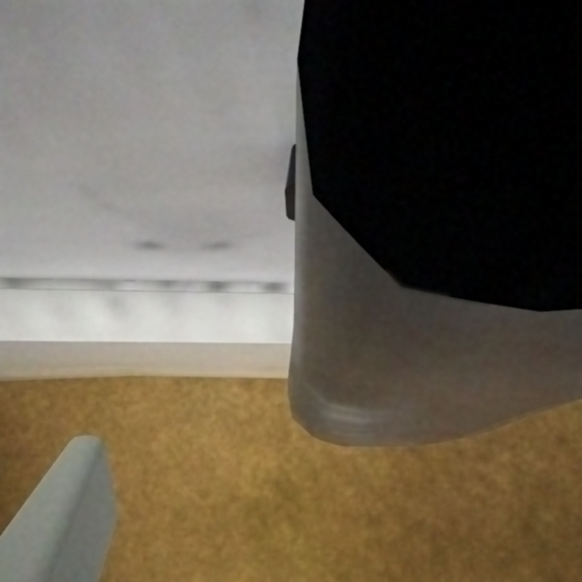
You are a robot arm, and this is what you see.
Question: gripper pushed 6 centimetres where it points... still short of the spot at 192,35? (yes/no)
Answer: no

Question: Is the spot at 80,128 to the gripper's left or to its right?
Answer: left

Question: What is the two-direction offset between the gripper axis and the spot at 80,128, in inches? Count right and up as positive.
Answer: [-2.1, 1.4]

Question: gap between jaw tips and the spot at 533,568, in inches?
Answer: 16.5

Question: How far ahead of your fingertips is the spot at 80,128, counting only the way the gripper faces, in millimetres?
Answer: 60

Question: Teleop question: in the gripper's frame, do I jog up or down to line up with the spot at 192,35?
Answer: up

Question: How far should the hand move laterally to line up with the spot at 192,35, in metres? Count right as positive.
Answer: -0.026

